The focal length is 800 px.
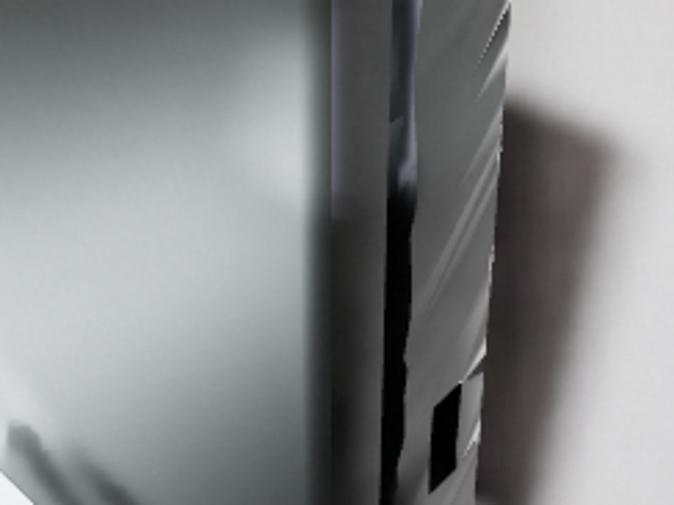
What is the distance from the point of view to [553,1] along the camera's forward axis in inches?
4.13

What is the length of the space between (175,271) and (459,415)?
1.70 inches

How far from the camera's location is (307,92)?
7.7 cm

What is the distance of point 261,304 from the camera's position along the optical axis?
0.304 feet

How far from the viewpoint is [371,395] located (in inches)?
3.78

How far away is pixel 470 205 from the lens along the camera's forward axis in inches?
3.93

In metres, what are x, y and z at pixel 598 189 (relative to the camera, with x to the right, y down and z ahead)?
(0.033, -0.009, 0.111)

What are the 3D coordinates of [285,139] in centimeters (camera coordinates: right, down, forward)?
(-0.5, -1.2, 8.1)

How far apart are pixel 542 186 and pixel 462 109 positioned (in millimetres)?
28

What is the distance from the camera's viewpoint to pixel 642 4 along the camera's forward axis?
0.324 feet

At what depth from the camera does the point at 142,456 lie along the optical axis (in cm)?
12.3

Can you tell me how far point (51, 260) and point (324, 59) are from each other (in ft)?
0.220

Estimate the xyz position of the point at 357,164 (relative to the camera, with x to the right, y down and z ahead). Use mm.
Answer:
(2, -9, 81)

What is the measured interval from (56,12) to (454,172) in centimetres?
5.5

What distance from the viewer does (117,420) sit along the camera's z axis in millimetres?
125

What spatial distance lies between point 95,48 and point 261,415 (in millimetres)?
50

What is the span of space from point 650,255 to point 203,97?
61 millimetres

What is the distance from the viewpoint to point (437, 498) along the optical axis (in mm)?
116
